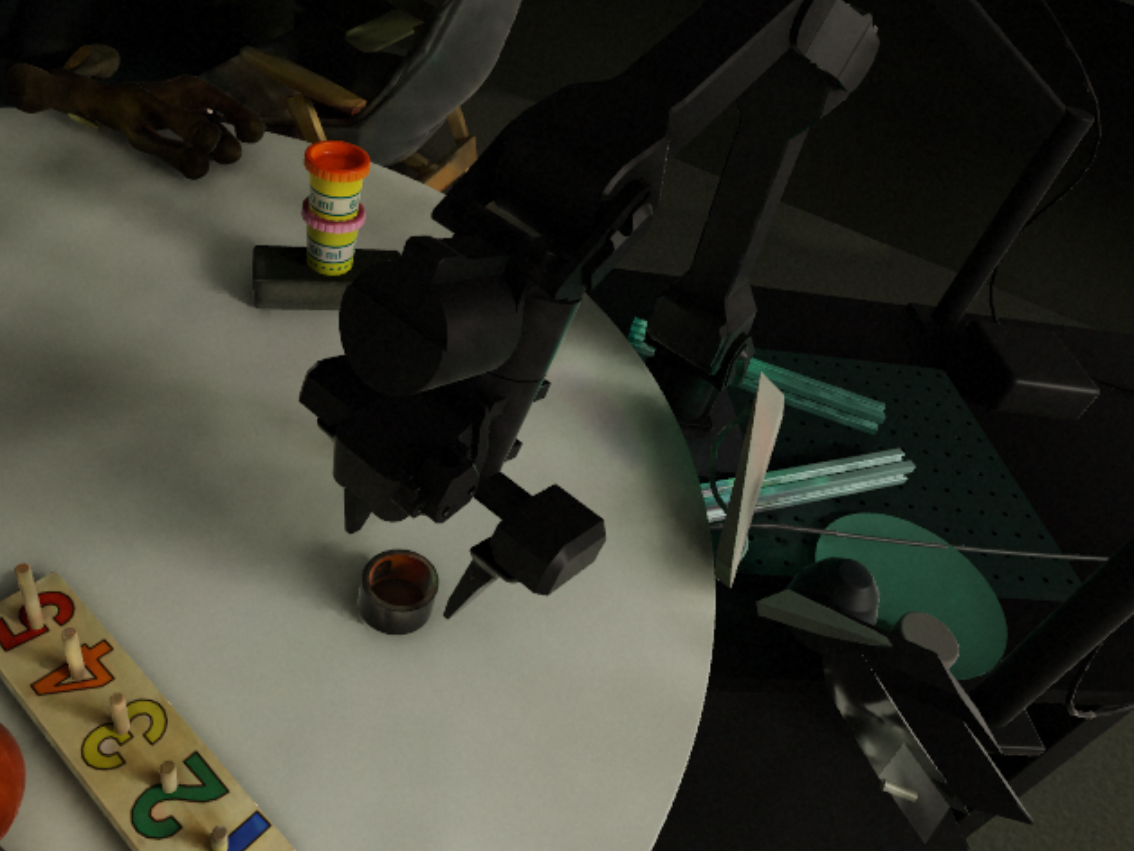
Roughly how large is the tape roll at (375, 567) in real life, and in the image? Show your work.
Physical size ≈ 5.0 cm
Edge pixels: (397, 550), (397, 634)
Apparent size = 634 − 550 = 84 px
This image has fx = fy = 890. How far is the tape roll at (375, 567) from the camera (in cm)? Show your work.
Distance from the camera = focal length × physical size ÷ apparent size = 890 × 5.0 ÷ 84 = 53.0 cm
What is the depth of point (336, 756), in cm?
47.9
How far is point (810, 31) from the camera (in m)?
0.502
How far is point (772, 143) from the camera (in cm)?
61.3
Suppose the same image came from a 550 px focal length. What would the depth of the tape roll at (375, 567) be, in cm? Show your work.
Distance from the camera = focal length × physical size ÷ apparent size = 550 × 5.0 ÷ 84 = 32.7 cm
